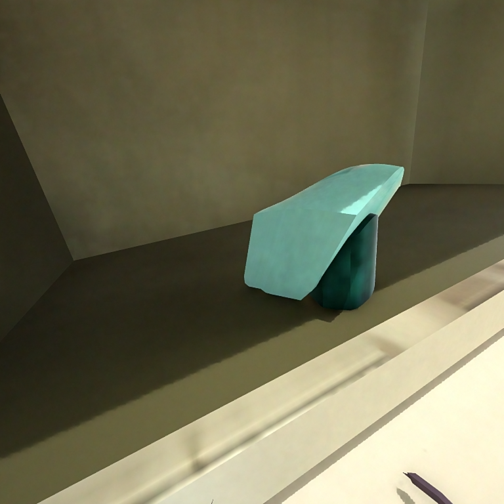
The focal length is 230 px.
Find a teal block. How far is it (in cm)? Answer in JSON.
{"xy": [309, 235], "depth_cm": 20.6}
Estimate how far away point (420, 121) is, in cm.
89.3
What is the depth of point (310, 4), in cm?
62.4
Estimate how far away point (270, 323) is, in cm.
23.8
